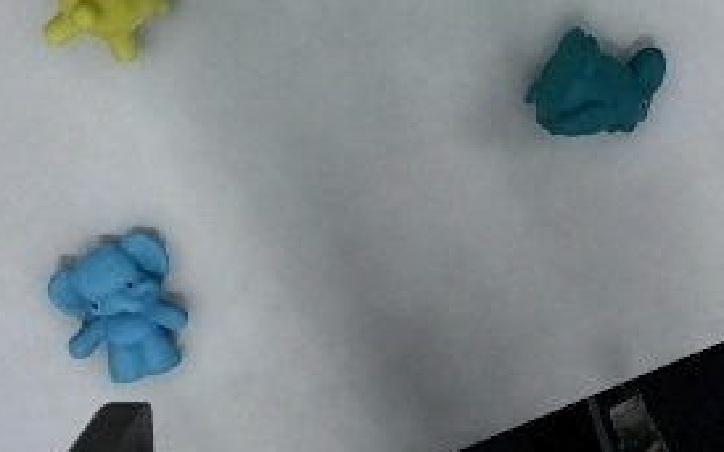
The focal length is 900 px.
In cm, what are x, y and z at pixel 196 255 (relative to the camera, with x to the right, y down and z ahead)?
(-10.5, 1.7, 58.9)

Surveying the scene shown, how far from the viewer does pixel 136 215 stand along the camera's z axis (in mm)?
583

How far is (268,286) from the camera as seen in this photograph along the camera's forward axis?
59.2cm

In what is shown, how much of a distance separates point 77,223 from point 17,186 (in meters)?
0.044

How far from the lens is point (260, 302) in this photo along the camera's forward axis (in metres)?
0.596

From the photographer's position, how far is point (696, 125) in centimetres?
53.6

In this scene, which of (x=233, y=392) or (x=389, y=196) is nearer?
(x=389, y=196)

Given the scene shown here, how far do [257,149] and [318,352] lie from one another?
14.1 centimetres

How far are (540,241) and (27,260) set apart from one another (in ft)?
1.078

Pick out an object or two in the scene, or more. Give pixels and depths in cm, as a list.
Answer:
- teal toy (585,99): 48.7 cm
- light blue toy (125,284): 56.6 cm

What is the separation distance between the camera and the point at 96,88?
0.557m

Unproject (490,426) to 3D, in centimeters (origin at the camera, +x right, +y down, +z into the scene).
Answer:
(8.6, 13.1, 61.4)

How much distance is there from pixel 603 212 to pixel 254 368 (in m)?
0.248

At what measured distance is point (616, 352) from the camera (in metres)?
0.589

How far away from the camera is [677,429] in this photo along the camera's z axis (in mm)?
1213

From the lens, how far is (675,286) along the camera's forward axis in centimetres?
57.1
